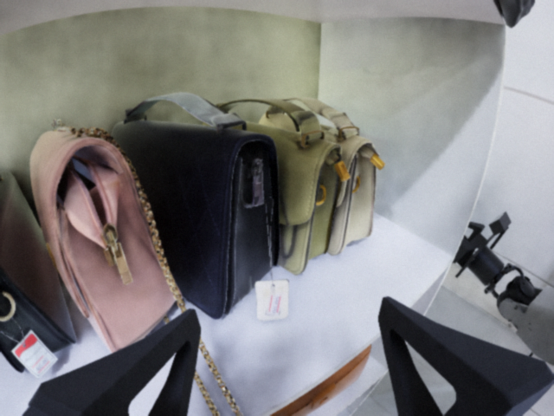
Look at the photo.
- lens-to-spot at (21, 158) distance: 220 mm
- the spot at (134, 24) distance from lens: 243 mm
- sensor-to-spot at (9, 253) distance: 133 mm
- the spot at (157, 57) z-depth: 282 mm
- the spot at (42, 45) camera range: 182 mm
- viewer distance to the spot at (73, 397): 36 mm
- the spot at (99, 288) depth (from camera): 145 mm
